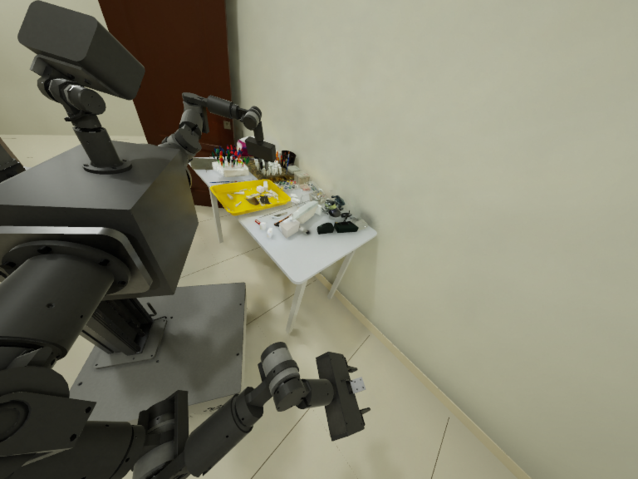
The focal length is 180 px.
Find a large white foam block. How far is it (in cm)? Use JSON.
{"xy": [303, 215], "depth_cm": 93.1}
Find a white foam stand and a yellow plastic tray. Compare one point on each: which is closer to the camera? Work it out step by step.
White foam stand: pixel (229, 170), depth ≈ 114.2 cm
Yellow plastic tray: pixel (223, 190), depth ≈ 101.2 cm
Comparison: 101.2 < 114.2
Closer to the camera: yellow plastic tray
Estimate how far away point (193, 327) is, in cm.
89.2
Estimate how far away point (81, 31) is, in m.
0.258
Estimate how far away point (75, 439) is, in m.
0.186
